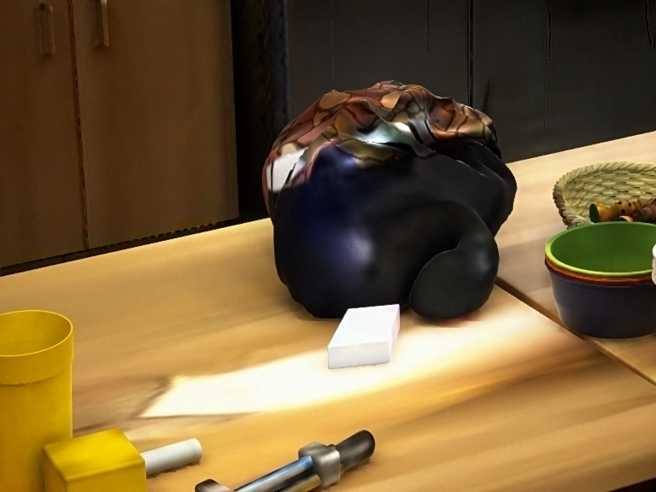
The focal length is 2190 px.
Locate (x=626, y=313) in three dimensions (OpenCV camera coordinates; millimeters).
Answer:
(266, 60, 1951)

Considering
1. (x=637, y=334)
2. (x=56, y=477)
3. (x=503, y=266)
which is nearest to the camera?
(x=56, y=477)

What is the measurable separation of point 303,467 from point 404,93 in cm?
51.5

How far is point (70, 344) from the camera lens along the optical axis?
1705 mm

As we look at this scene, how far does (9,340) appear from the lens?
1.751m

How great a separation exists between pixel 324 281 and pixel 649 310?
0.296 meters

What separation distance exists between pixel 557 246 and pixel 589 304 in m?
0.082

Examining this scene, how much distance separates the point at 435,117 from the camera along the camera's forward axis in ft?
7.055

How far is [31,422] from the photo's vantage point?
5.581ft

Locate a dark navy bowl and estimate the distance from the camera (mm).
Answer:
(610, 318), 1954 mm

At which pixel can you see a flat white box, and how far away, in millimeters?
(360, 342), 1929 millimeters

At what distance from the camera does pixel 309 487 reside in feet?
5.655

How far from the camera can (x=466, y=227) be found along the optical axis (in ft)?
6.596

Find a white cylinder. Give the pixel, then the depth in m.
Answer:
(171, 452), 1.766 m

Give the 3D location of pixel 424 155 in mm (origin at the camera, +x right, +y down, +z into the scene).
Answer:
(91, -85, 2064)

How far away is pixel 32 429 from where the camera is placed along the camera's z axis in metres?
1.704

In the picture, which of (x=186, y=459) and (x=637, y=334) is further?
(x=637, y=334)

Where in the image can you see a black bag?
(351, 171)

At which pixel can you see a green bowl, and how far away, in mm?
[617,244], 2045 mm

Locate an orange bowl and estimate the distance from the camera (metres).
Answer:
[624, 282], 1.936 metres

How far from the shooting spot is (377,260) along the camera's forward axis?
2.000 m

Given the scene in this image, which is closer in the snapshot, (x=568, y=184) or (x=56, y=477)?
(x=56, y=477)

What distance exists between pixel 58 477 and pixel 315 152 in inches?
19.17
